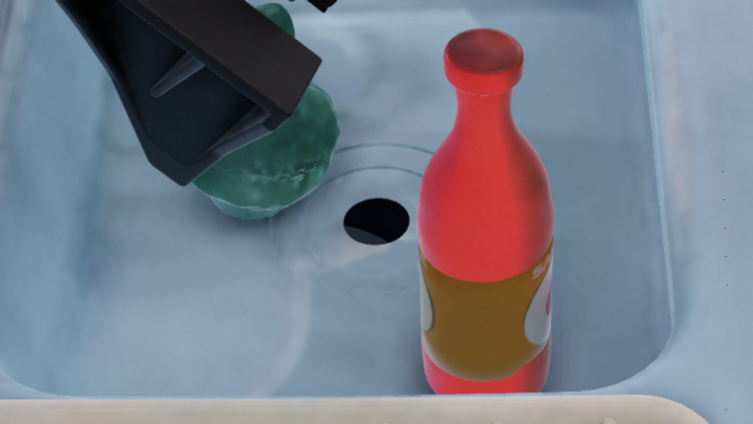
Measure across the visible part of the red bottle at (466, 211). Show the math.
Actual size ≈ 3.3 cm
Opposite edges: (416, 211), (553, 211)
Size in the image = 553 - 416 = 137 px
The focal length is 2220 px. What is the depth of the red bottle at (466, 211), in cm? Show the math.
Depth = focal length * actual size / size in the image = 2220 * 3.3 / 137 = 53.5 cm
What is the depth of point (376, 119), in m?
0.653
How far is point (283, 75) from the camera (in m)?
0.522
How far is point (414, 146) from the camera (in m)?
0.645
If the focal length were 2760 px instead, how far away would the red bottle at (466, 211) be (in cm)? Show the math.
Depth = focal length * actual size / size in the image = 2760 * 3.3 / 137 = 66.5 cm
